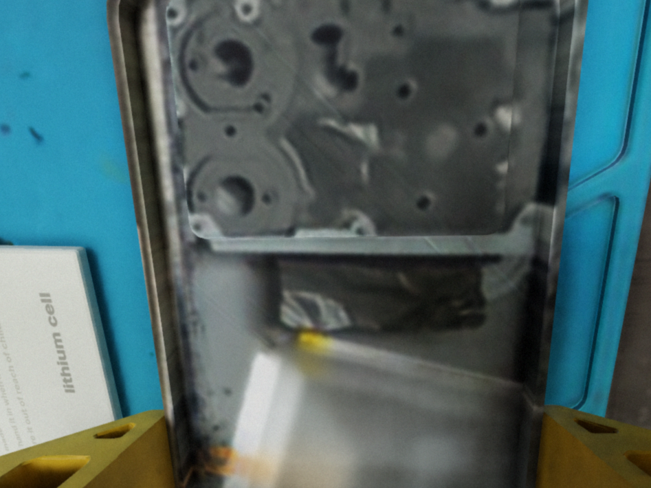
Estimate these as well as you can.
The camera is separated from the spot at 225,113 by 3 inches.
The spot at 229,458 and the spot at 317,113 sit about 3 inches from each other.
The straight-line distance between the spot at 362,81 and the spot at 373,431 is 3 inches.
